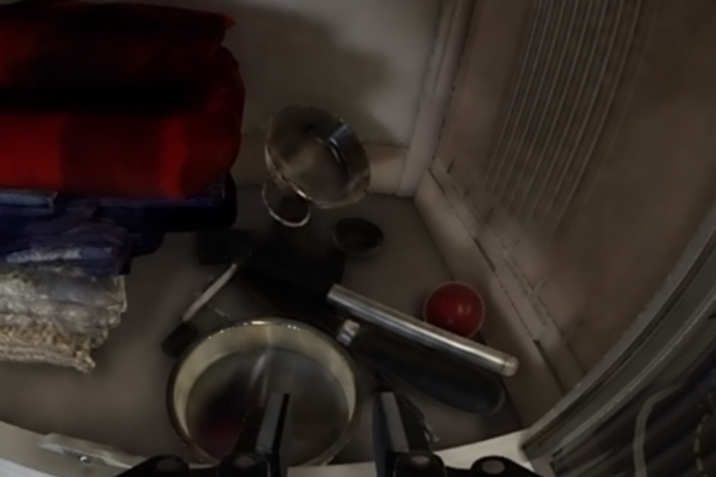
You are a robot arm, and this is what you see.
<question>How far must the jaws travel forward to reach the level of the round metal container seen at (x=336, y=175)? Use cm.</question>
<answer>Counting only the direction the gripper points, the round metal container seen at (x=336, y=175) is ahead of the jaw tips by 17.1cm.</answer>
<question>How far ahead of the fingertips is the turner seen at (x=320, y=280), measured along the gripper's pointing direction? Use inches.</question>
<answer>For the fingertips to be even with the turner seen at (x=320, y=280), the arm must advance 4.4in.</answer>
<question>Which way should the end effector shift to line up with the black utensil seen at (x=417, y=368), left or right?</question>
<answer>Horizontally, the black utensil seen at (x=417, y=368) is offset from the gripper to the right.</answer>
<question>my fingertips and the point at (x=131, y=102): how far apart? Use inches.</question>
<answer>Measured from the fingertips, the point at (x=131, y=102) is 5.8in away.</answer>
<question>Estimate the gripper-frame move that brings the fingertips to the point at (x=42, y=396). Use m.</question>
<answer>In the end effector's own frame, reaching the point at (x=42, y=396) takes a move of 0.153m left, 0.030m down and 0.028m forward.</answer>
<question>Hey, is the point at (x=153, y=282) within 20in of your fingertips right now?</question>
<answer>yes</answer>
